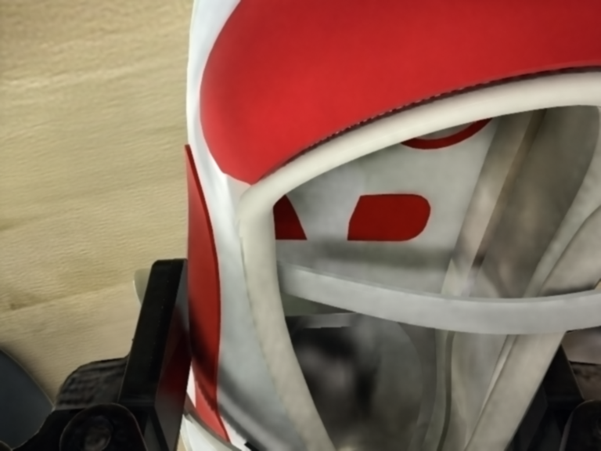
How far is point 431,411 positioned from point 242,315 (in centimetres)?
10.9

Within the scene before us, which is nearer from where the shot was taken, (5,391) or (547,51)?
(547,51)

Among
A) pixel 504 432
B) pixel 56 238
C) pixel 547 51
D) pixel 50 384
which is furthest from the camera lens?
pixel 50 384

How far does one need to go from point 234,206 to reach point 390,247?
2.85 inches

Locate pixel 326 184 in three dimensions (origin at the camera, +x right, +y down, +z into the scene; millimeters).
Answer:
(6, -9, 122)

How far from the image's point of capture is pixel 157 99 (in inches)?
7.81

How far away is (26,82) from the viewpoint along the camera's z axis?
7.66 inches

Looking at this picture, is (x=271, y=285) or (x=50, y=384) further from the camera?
(x=50, y=384)

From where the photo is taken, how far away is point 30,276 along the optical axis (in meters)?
0.252

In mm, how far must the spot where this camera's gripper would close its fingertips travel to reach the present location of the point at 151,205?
112

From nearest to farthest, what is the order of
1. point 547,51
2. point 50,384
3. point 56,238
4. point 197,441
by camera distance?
point 547,51, point 197,441, point 56,238, point 50,384

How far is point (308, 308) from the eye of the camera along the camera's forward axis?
0.485 ft

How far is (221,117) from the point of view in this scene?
0.061 metres

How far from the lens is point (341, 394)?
4.90 inches

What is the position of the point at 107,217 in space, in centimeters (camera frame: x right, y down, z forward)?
(-7.7, -0.3, 23.1)

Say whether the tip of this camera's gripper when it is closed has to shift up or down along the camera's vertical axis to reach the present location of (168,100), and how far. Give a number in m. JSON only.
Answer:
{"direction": "up", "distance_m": 0.052}

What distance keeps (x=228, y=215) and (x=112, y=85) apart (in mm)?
140

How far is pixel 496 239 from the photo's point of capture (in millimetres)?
120

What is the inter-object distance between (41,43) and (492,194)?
149 millimetres

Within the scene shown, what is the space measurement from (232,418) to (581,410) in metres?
0.067

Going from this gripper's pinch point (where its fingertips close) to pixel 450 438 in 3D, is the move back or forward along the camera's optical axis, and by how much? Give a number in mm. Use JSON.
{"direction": "forward", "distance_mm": 35}

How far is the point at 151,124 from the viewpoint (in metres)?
0.204

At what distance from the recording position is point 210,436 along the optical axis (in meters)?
0.120

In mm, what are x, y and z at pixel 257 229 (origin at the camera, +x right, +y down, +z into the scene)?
(-5, 1, 70)

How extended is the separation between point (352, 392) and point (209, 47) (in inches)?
3.22

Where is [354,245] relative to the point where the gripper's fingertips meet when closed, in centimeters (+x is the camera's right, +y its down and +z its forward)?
(0.4, -0.5, -0.6)

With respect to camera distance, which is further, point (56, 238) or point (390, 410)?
point (56, 238)
